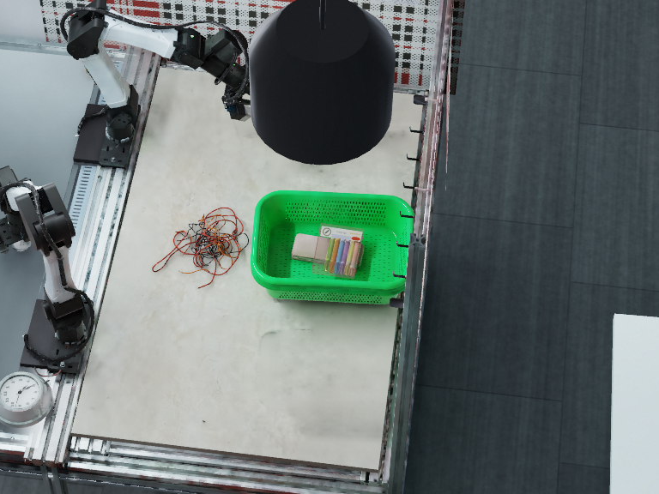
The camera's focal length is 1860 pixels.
what depth is the white clock near x=8, y=403 at
I need it in feet.
13.6 feet
In this image, which is closer: pixel x=549, y=237 or the green basket near x=387, y=296?
the green basket near x=387, y=296
Depth estimate for the clear box near x=339, y=238, please. I need it in feet.
14.5 feet
Please tell me the depth of pixel x=206, y=141 as seen from the camera. I need it in feet.
15.3 feet
Looking at this photo, what's the depth of pixel x=150, y=65, in feet?
15.8 feet
Would pixel x=213, y=237 be more than 30 feet from the camera in this shot?
no
What depth does the camera see pixel x=148, y=195 at, in feet?
15.0 feet
Pixel x=238, y=8 is less than 10 feet from camera, true?
no
